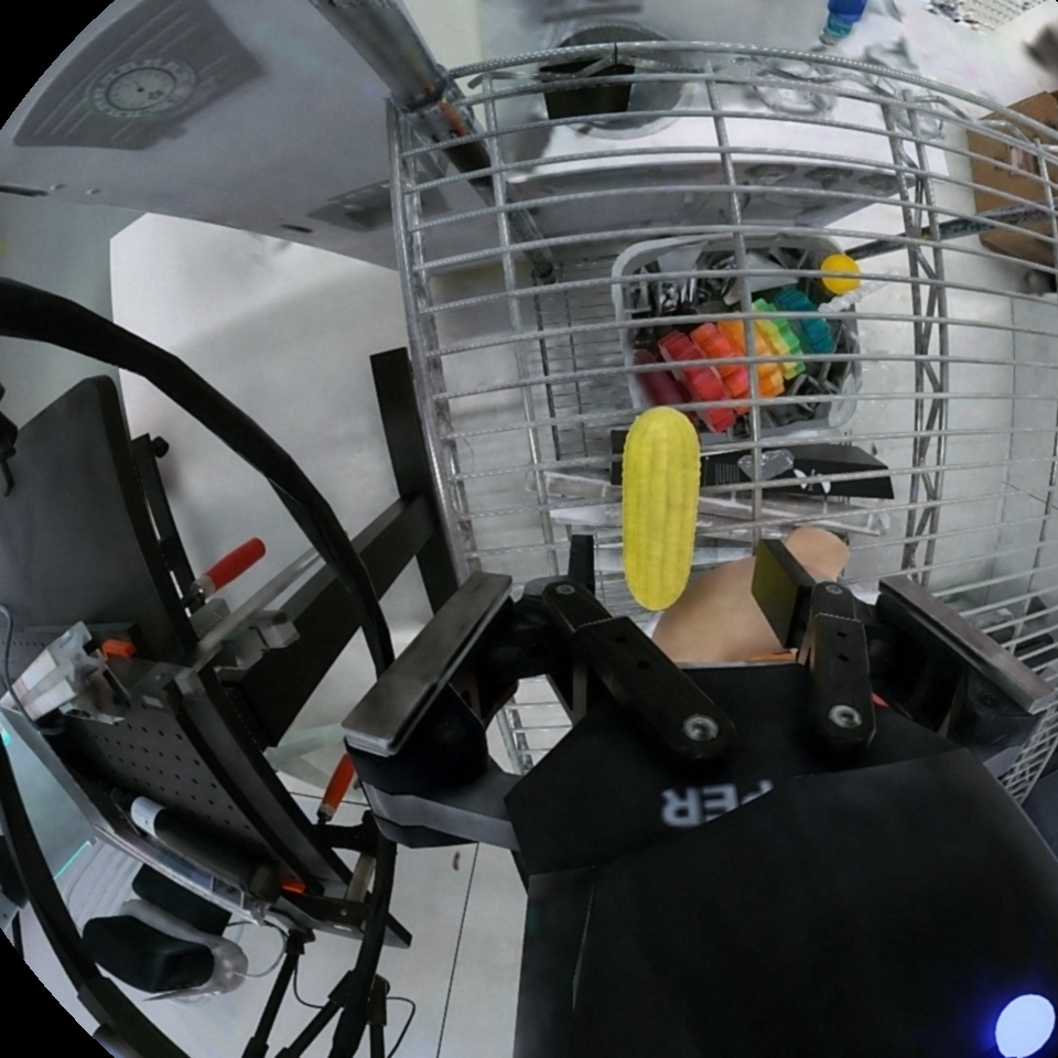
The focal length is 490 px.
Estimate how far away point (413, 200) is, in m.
0.188
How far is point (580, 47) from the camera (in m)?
0.143
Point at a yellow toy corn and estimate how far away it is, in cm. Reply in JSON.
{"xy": [667, 476], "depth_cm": 19.0}
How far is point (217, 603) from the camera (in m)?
0.297
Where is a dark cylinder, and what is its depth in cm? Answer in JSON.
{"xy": [216, 848], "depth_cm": 26.2}
